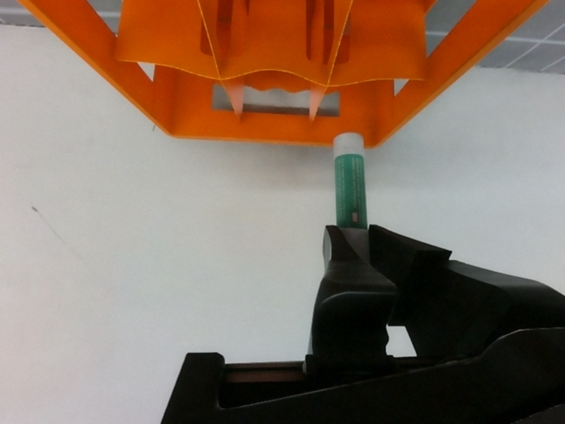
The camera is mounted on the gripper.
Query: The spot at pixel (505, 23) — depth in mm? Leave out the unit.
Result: 74
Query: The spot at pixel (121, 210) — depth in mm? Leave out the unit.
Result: 192
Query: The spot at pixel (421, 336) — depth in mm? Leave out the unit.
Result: 78
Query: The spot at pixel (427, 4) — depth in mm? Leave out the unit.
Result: 115
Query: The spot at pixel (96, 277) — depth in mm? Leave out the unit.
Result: 183
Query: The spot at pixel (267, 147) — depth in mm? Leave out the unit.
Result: 209
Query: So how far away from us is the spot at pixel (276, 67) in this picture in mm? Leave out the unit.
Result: 108
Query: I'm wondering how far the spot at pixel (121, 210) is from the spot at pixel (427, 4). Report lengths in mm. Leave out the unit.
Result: 303
